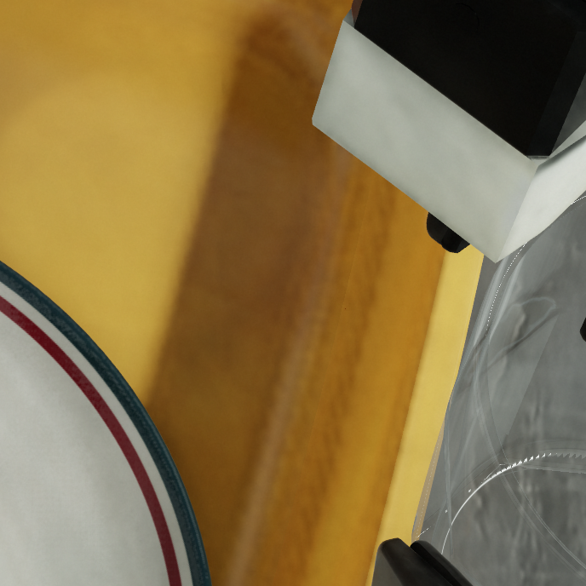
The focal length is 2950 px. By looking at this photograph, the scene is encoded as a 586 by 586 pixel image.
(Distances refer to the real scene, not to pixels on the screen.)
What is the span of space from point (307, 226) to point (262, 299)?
0.02 meters

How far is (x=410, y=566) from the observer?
484 millimetres

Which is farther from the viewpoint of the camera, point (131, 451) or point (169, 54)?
point (169, 54)

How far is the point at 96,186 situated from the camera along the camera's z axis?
67.4cm

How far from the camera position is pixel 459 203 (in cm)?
35.7

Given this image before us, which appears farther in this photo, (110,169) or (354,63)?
(110,169)

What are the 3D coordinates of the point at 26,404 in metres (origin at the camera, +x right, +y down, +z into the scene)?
(-0.055, 0.023, 0.607)

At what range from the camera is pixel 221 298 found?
2.190 feet

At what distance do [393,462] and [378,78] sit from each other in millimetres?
237

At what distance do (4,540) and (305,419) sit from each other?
0.08 m

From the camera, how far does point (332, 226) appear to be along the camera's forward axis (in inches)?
26.78

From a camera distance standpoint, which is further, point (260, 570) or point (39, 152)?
point (39, 152)

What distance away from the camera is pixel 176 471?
1.955ft

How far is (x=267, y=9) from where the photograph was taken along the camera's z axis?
701mm

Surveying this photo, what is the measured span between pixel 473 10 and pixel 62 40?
366 mm

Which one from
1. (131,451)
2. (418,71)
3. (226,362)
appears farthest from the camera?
(226,362)

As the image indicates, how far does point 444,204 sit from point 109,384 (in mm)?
252

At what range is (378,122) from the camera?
357mm

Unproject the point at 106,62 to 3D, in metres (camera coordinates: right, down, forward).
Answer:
(-0.044, -0.054, 0.690)

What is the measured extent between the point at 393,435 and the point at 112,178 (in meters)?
0.12

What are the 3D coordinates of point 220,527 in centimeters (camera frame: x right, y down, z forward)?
(-1.6, 5.1, 64.1)

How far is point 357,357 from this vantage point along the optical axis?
0.65 metres

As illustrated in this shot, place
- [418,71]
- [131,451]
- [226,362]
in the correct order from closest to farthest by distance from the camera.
[418,71] < [131,451] < [226,362]
